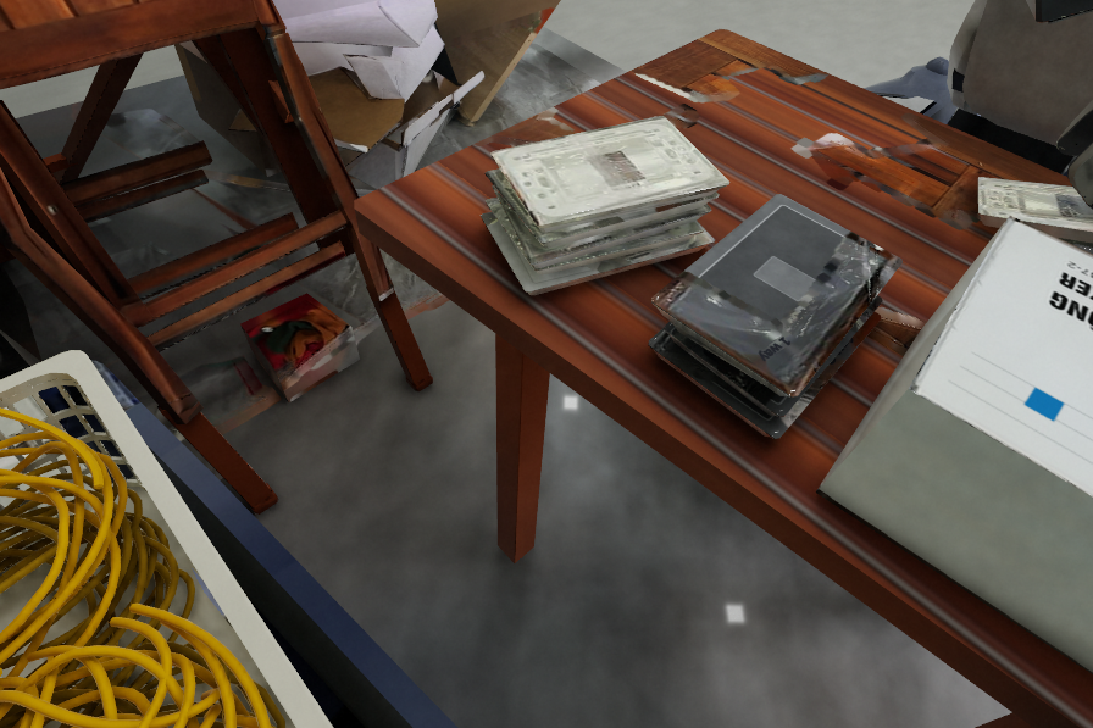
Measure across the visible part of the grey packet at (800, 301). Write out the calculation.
Actual size ≈ 8.8 cm
Edge pixels: (722, 240), (844, 336)
Size in the image = √((844 − 722)² + (336 − 240)²) = 155 px
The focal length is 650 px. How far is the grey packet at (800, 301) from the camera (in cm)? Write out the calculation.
Distance from the camera = focal length × actual size / size in the image = 650 × 8.8 / 155 = 36.9 cm
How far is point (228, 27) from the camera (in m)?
0.712
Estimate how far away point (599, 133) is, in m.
0.422
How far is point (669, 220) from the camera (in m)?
0.409
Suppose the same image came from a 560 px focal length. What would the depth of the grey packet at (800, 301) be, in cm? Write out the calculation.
Distance from the camera = focal length × actual size / size in the image = 560 × 8.8 / 155 = 31.8 cm
